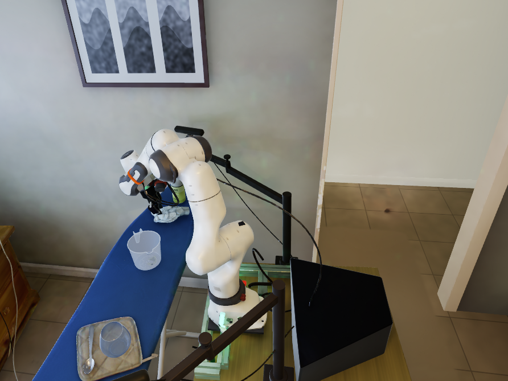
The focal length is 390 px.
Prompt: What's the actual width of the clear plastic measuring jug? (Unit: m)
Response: roughly 0.13 m

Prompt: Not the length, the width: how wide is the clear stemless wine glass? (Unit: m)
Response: roughly 0.10 m

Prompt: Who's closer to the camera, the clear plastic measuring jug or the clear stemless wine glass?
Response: the clear stemless wine glass

